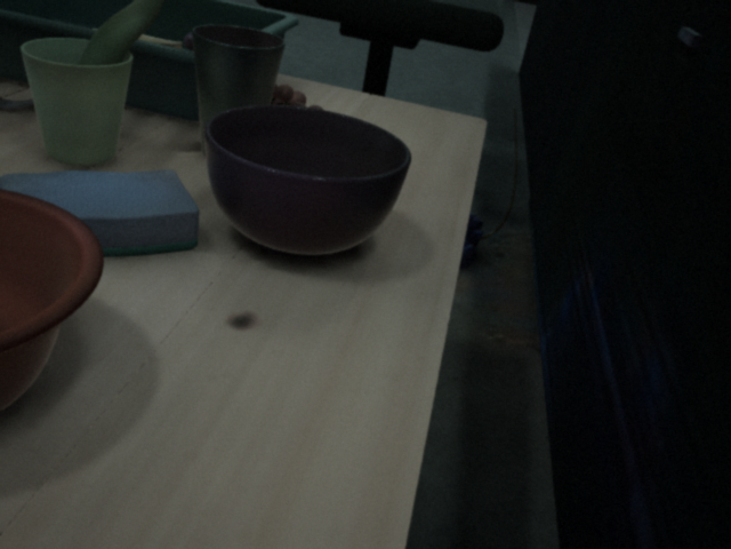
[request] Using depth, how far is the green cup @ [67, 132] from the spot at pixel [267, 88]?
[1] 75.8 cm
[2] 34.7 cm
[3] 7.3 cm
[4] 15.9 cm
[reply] 4
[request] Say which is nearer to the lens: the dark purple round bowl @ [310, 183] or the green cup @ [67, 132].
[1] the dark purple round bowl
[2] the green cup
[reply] 1
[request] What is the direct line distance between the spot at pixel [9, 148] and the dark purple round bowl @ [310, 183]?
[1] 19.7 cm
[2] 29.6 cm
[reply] 2
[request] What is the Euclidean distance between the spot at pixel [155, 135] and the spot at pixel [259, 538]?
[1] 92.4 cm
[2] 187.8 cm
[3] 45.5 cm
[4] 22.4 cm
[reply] 3
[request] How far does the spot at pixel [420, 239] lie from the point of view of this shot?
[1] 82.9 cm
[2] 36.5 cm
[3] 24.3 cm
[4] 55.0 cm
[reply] 4
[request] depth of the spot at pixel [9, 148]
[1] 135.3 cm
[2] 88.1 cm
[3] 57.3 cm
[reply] 3
